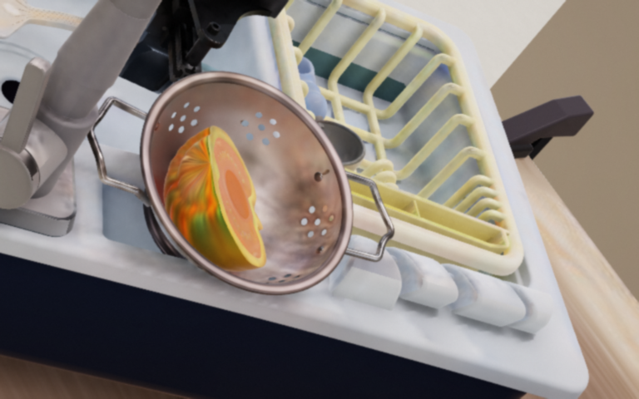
- Does the spot at pixel 175,20 sit beyond the 1.2 m mark from the camera?
[A] No [B] Yes
- A
- the metal colander at 275,167 further than 1.2 m from cam
[A] Yes [B] No
- B
- Camera distance of the spot at pixel 390,53?
[A] 0.217 m [B] 0.829 m [C] 0.424 m [D] 0.111 m
- B
- ok so the spot at pixel 174,347 and the spot at pixel 182,119, which one is further away from the camera in this shot
[A] the spot at pixel 174,347 [B] the spot at pixel 182,119
- B
- What is the distance between the yellow dish drainer at 418,214 and the spot at pixel 463,374, measured point to point?
[A] 0.082 m [B] 0.050 m [C] 0.030 m
- A
- Find the distance between the yellow dish drainer at 418,214 and the camera.
[A] 1.097 m [B] 0.688 m
- B
- How far is it from the spot at pixel 175,20 over to the metal colander at 275,167?
[A] 0.118 m [B] 0.076 m [C] 0.183 m [D] 0.284 m
- B
- Let me know whether the spot at pixel 463,374 is farther from the camera than 0.3 m.
[A] Yes [B] No
- A
